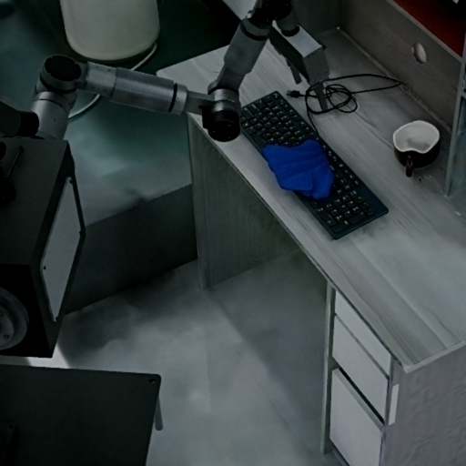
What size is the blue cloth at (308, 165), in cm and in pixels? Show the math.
Physical span ≈ 11.8 cm
Opposite edges: (277, 181), (326, 156)
Span in pixels = √((326 − 277)² + (181 − 156)²) = 55 px
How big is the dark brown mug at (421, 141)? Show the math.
Physical span ≈ 10.5 cm
Opposite edges: (396, 157), (438, 132)
Span in pixels = √((438 − 396)² + (157 − 132)²) = 49 px
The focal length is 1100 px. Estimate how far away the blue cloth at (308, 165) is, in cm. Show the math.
Depth = focal length × physical span ÷ span in pixels = 1100 × 11.8 ÷ 55 = 236.0 cm
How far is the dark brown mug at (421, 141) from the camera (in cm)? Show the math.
Depth = focal length × physical span ÷ span in pixels = 1100 × 10.5 ÷ 49 = 235.7 cm
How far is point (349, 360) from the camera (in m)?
2.32
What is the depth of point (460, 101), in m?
2.09
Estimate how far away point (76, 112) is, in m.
3.18
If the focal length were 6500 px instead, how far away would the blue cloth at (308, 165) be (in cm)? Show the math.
Depth = focal length × physical span ÷ span in pixels = 6500 × 11.8 ÷ 55 = 1394.5 cm
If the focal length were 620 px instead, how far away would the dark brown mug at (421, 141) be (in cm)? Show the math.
Depth = focal length × physical span ÷ span in pixels = 620 × 10.5 ÷ 49 = 132.9 cm
